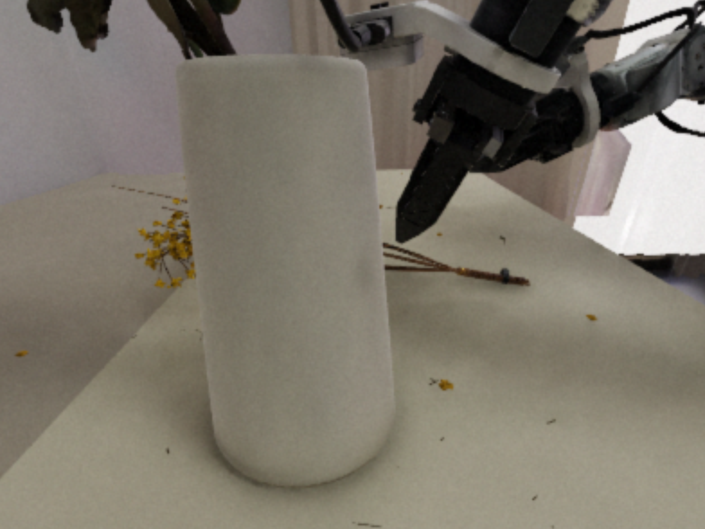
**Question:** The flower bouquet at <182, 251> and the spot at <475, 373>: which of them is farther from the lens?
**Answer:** flower bouquet at <182, 251>

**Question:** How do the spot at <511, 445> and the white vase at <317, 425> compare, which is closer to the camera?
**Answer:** white vase at <317, 425>

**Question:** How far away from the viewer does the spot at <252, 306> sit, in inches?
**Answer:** 4.3

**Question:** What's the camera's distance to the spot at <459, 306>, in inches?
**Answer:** 10.4

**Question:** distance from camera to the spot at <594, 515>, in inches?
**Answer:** 4.8

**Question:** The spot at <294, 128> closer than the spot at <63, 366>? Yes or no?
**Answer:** yes

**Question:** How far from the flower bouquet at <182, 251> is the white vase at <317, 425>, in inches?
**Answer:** 5.9

